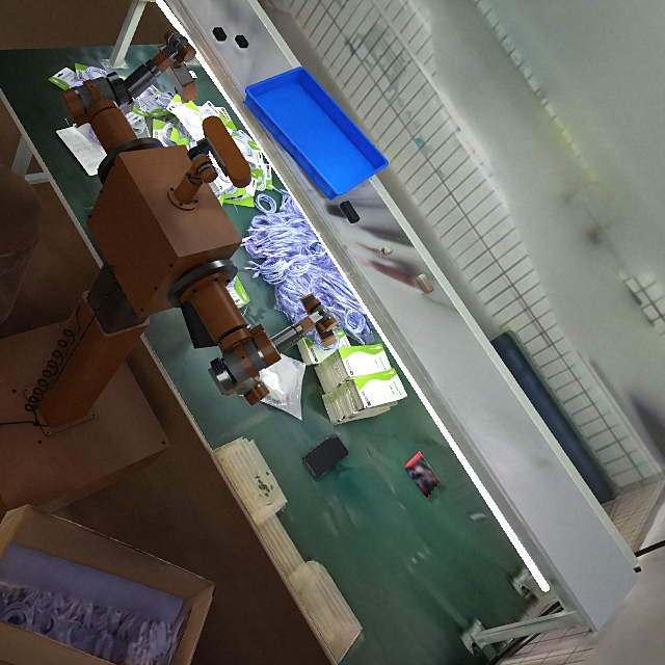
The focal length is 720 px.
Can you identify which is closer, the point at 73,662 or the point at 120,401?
the point at 73,662

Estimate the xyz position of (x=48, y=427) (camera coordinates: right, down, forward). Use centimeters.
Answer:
(-90.5, 30.3, 229.2)

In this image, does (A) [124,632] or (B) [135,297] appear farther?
(A) [124,632]

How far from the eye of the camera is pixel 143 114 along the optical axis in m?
2.399

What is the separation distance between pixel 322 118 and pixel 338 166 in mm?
192

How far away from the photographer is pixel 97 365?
1.990 metres

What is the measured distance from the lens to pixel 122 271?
1.645 metres

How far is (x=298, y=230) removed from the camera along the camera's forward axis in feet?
8.367

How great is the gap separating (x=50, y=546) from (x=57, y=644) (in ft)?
1.276

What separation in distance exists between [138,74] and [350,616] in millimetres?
1629

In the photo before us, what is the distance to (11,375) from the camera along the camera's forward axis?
2.323 meters

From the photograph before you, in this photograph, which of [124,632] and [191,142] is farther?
[191,142]

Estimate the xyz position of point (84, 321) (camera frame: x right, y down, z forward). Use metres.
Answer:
(-0.651, -0.029, 1.891)

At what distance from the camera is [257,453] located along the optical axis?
2.098 metres

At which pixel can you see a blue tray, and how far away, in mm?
(306,135), 2213 mm

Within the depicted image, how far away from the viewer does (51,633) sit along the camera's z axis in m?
2.114

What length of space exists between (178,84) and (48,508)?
4.556ft

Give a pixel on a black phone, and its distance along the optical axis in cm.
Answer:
(330, 445), 223.9 cm

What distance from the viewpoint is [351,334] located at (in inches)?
97.55
